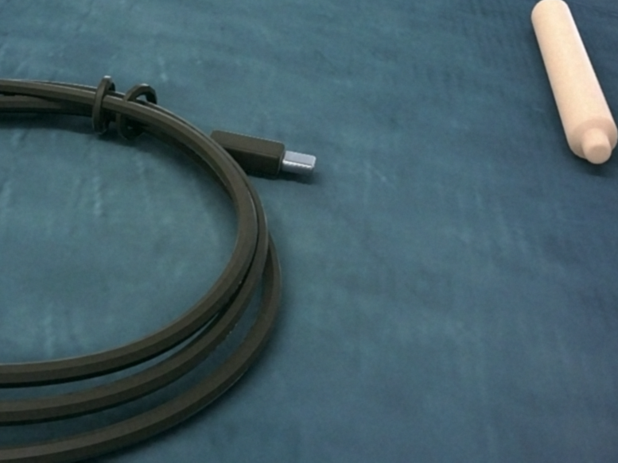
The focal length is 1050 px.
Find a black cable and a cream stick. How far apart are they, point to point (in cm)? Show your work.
Black cable: at (225, 294), depth ≈ 16.4 cm
Cream stick: at (573, 63), depth ≈ 26.6 cm
Offset across the image ≈ 10.2 cm
Depth offset = 26.6 - 16.4 = 10.2 cm
Total distance = √(offset across the image² + depth offset²) = √(10.2² + 10.2²) = 14.4 cm
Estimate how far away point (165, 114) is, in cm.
21.5
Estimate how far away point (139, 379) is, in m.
0.148
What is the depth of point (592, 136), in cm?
23.6
